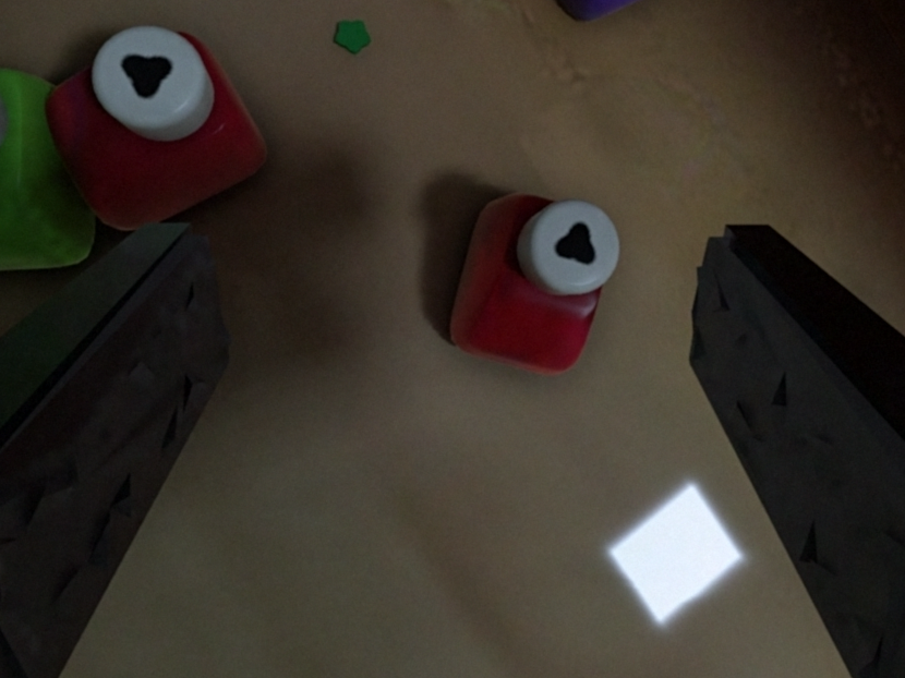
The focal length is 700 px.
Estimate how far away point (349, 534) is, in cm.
13.1
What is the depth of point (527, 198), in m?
0.12
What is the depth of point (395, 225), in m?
0.14
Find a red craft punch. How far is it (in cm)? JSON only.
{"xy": [177, 112], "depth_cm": 10.2}
